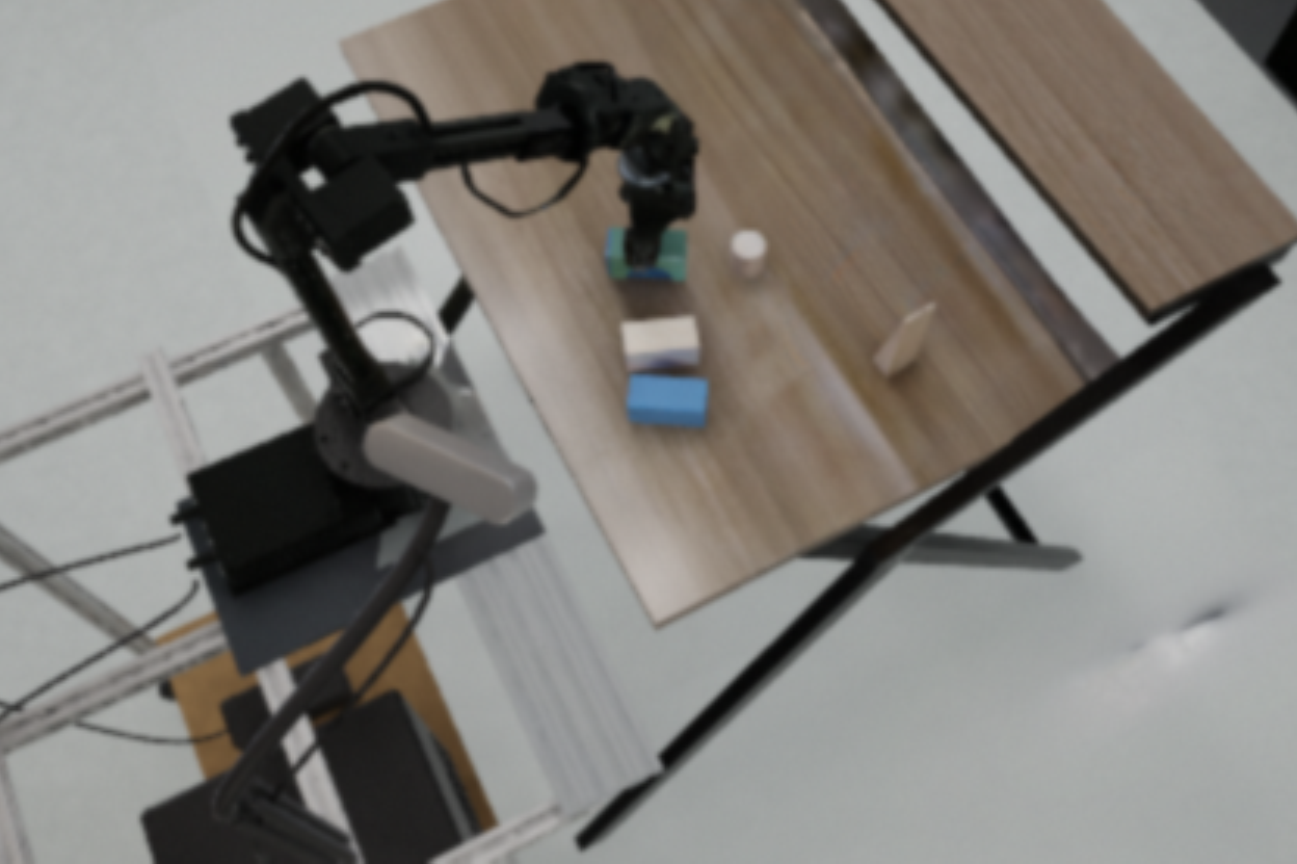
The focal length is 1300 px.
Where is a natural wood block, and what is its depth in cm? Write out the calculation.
Position in the image: (646, 344)
Edges: (623, 347), (698, 340)
Size in the image = sqrt((698 - 623)**2 + (347 - 340)**2) = 75 px
Actual size ~ 6.0 cm
Distance from the camera = focal length * actual size / size in the image = 1300 * 6.0 / 75 = 104.0 cm
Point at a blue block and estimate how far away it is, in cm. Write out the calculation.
Position in the image: (687, 407)
Edges: (627, 398), (707, 403)
Size in the image = sqrt((707 - 627)**2 + (403 - 398)**2) = 80 px
Actual size ~ 6.3 cm
Distance from the camera = focal length * actual size / size in the image = 1300 * 6.3 / 80 = 102.4 cm
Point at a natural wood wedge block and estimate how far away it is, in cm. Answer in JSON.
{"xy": [899, 341], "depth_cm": 100.6}
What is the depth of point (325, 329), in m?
0.81
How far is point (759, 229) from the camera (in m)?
1.12
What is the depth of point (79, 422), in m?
1.09
